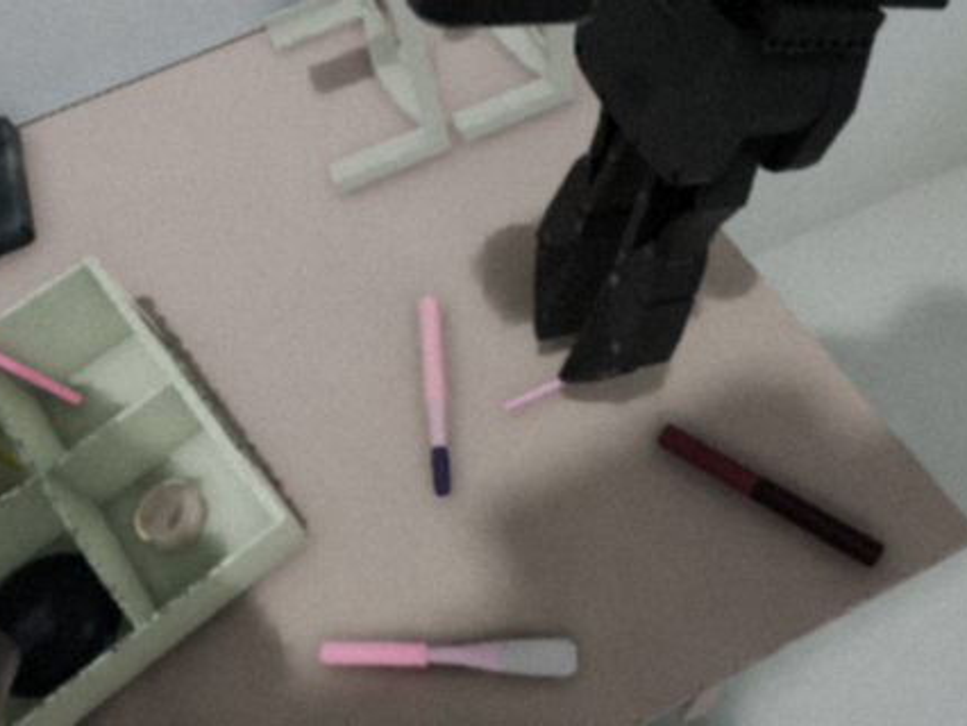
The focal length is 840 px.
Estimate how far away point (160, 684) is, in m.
0.37
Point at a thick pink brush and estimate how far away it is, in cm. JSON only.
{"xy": [432, 321], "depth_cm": 43.2}
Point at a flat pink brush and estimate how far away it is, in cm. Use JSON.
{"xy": [520, 652], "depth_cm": 34.8}
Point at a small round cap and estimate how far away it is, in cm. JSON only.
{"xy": [182, 518], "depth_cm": 39.1}
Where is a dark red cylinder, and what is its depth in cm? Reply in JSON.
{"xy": [704, 452], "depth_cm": 37.3}
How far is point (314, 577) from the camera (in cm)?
38.3
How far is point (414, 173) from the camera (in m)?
0.50
